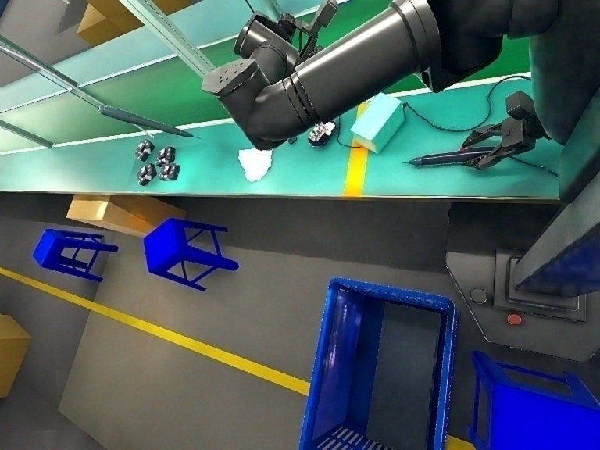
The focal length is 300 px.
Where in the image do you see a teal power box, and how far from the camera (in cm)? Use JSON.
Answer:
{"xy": [381, 109], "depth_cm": 95.1}

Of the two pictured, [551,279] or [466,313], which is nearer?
[551,279]

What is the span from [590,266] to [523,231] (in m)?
0.672

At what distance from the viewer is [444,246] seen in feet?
4.889

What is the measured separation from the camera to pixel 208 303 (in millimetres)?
2078

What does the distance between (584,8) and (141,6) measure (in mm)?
1014

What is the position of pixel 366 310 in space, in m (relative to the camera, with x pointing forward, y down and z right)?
(1.405, 0.399, 0.308)

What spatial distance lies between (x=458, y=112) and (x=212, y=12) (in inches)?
63.38

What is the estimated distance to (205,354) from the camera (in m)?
1.973

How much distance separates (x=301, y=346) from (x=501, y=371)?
965 millimetres

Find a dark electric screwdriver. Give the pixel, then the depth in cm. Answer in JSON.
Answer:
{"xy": [441, 158], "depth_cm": 88.3}

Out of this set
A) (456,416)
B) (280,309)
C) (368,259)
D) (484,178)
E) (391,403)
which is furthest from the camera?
(280,309)

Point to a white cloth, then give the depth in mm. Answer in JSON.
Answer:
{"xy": [251, 162], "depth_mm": 1259}

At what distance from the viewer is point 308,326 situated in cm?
169.9

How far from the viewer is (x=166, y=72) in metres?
1.851

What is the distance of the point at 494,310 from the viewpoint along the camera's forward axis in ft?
3.576

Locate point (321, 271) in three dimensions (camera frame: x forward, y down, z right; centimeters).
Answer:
(175.6, 27.1, 12.5)

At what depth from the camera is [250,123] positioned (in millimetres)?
440

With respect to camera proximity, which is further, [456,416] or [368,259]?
[368,259]

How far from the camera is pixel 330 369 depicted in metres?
1.134
